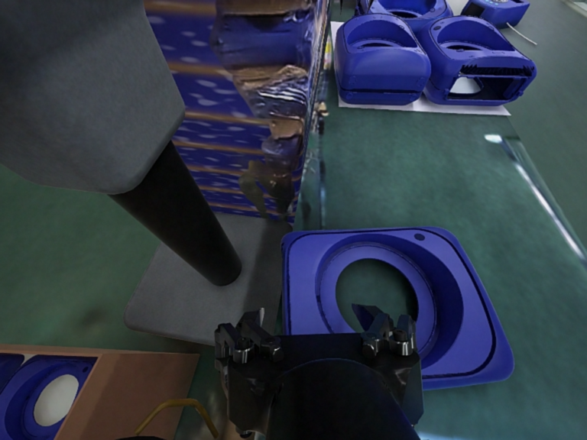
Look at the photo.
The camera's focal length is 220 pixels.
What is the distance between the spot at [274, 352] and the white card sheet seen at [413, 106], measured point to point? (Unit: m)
Around 0.540 m

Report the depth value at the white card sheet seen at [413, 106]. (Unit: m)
Around 0.461 m

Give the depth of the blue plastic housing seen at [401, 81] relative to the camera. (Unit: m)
Around 0.412 m

